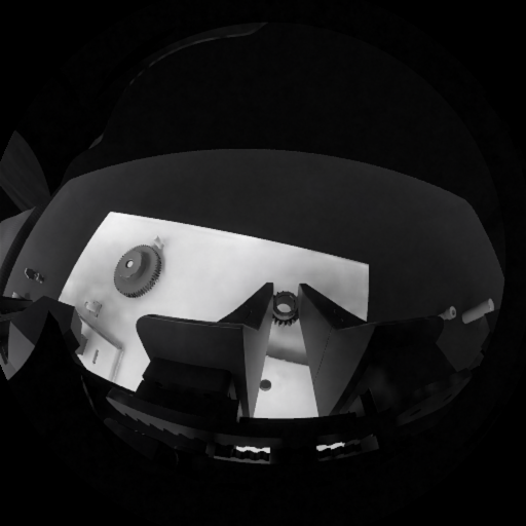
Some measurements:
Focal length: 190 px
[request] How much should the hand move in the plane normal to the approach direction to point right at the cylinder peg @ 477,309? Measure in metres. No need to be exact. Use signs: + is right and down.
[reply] [0.25, 0.04]
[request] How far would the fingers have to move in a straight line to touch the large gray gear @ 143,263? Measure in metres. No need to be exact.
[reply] 0.15
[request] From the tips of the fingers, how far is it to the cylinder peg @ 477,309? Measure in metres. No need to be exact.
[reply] 0.25
